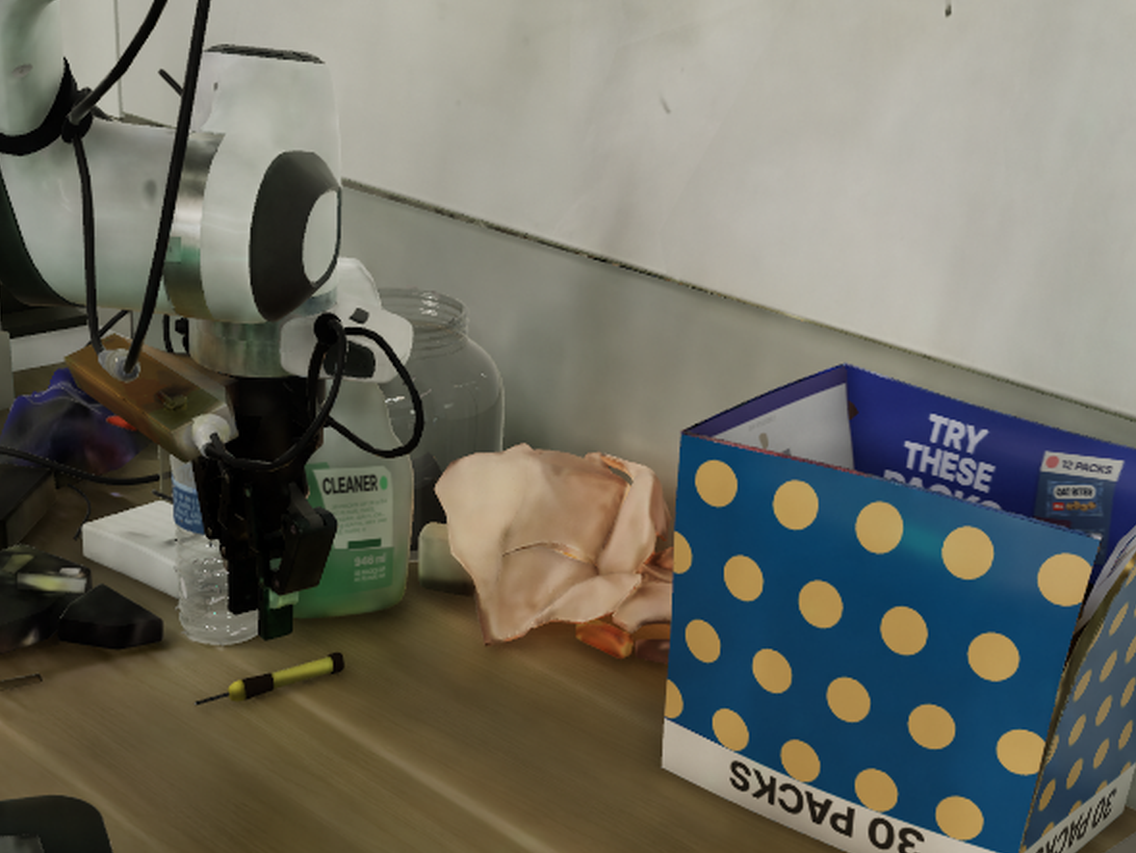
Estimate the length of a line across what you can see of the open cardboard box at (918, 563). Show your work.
Actual size ≈ 28.4 cm
Opposite edges: (837, 847), (964, 402)
Size in the image = √((964 - 837)² + (847 - 402)²) = 463 px
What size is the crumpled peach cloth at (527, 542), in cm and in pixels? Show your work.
Actual size ≈ 16.3 cm
Opposite edges: (450, 550), (667, 529)
Size in the image = √((667 - 450)² + (550 - 529)²) = 218 px
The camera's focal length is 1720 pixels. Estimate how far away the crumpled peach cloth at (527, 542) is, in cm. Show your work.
Distance from the camera = focal length × actual size / size in the image = 1720 × 16.3 / 218 = 128.6 cm
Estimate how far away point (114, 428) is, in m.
1.518
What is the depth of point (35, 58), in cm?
81.3
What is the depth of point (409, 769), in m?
1.084
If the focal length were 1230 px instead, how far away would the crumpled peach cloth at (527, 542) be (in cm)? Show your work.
Distance from the camera = focal length × actual size / size in the image = 1230 × 16.3 / 218 = 92.0 cm
